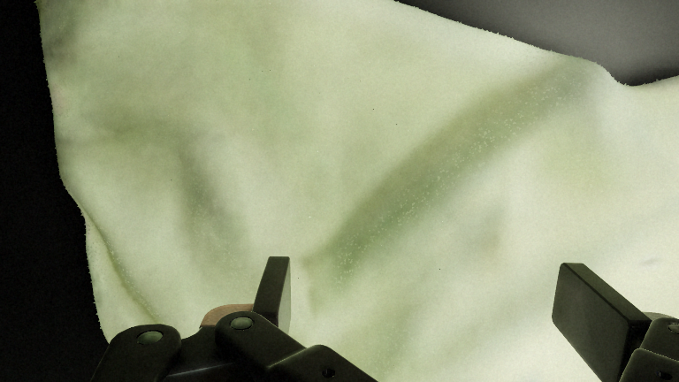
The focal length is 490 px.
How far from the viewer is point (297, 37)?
182mm

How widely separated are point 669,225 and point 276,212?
0.501 ft

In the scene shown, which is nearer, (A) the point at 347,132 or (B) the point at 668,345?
(B) the point at 668,345

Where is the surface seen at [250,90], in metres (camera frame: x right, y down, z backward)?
(-0.034, -0.039, -0.190)

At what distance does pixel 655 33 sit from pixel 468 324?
13.7 centimetres

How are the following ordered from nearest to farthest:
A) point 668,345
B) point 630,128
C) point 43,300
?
point 668,345 < point 630,128 < point 43,300

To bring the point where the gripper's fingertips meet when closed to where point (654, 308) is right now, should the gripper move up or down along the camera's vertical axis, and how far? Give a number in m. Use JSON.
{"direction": "down", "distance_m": 0.021}

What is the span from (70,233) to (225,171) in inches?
3.33

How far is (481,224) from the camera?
0.609ft

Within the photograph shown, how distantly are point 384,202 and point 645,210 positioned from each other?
9.8 centimetres

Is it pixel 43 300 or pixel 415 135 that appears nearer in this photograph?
pixel 415 135

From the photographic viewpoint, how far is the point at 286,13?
0.586 feet

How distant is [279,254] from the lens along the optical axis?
0.191m

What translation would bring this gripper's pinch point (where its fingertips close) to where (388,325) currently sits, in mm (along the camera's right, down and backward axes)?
(-7, 28, -28)

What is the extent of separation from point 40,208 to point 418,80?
170 mm

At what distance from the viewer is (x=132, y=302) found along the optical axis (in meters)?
0.207

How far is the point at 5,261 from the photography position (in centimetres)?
22.0

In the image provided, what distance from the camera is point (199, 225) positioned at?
0.194 meters

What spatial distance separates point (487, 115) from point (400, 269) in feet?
0.222

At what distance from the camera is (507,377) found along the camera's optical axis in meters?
0.198

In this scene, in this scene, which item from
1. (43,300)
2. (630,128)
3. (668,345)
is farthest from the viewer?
(43,300)

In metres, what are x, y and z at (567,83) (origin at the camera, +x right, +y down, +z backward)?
(0.081, -0.038, -0.173)

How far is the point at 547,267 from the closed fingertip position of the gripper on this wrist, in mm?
59

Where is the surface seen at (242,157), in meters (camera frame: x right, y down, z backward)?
(-0.038, -0.013, -0.193)

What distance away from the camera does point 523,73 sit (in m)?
0.180

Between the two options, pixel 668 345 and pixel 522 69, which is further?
pixel 522 69

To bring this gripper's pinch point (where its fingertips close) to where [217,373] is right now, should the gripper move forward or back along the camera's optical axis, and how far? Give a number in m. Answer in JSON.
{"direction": "back", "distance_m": 0.065}
